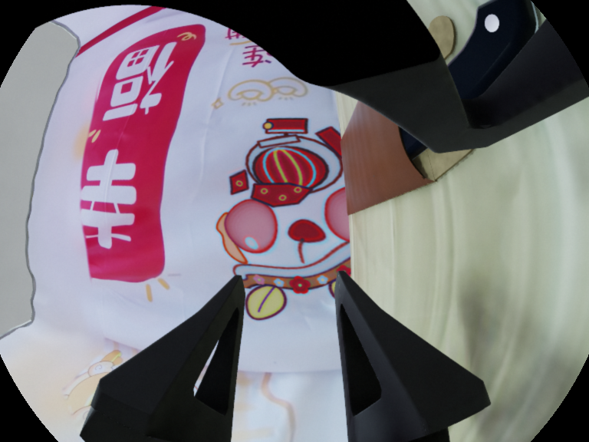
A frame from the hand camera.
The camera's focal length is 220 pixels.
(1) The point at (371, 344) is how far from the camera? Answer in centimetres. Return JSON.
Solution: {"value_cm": 5.2}
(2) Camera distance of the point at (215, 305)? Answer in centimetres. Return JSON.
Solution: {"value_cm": 7.1}
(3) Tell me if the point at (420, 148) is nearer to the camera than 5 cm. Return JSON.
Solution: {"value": false}
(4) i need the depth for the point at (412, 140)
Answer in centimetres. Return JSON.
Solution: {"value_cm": 11.0}
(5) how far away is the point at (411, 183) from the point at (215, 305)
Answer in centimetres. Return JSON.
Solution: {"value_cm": 12.7}
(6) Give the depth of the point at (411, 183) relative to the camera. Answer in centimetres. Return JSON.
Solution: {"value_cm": 12.6}
